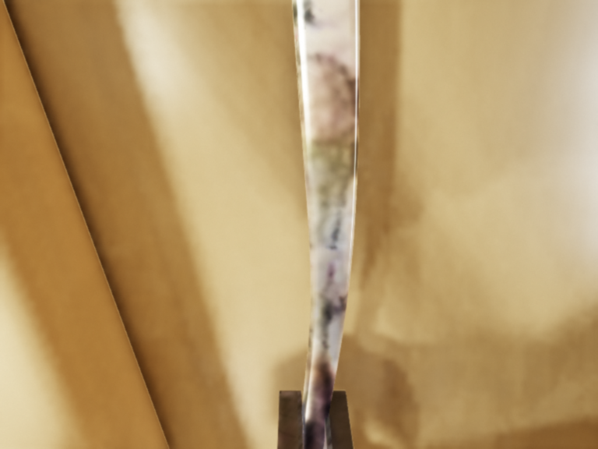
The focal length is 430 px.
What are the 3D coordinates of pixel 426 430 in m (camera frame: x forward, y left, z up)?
(0.182, -0.054, -0.087)

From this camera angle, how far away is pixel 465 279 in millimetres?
160

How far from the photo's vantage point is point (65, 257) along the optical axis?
13.5cm

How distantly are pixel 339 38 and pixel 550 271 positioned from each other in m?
0.12

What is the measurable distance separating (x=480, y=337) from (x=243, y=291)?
0.308 ft

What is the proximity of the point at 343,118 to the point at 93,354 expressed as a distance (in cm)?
11.1

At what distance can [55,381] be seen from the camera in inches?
4.71

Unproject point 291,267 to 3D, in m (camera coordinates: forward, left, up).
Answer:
(0.158, 0.003, -0.016)

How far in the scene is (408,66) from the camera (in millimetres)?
137

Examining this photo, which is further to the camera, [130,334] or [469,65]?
[130,334]

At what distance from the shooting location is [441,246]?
0.512 ft

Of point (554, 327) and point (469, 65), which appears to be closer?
point (469, 65)

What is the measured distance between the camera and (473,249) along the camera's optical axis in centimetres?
15.6

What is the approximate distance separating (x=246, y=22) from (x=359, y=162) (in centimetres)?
5.7

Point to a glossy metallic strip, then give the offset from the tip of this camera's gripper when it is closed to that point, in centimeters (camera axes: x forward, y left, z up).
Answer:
(331, 107), offset (-3.9, -0.3, 8.4)

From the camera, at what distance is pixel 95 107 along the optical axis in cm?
14.0

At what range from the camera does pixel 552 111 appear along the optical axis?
0.464 feet
